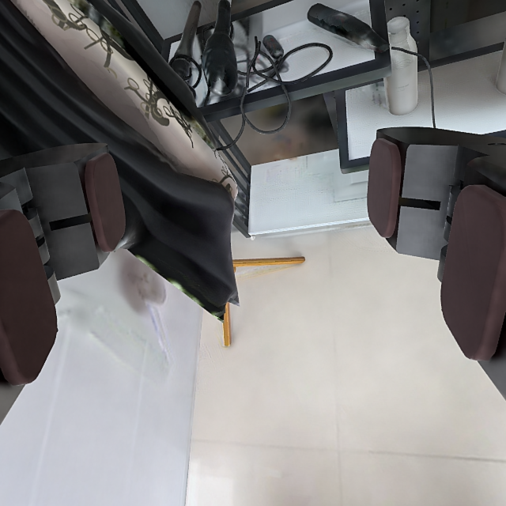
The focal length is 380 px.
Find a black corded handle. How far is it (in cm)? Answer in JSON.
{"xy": [338, 24], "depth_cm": 76.8}
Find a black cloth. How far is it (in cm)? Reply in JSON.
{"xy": [134, 47], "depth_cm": 57.0}
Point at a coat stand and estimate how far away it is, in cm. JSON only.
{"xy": [287, 260], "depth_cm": 136.6}
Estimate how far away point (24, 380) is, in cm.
6.6
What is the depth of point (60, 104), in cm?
50.4
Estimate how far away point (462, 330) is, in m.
0.072
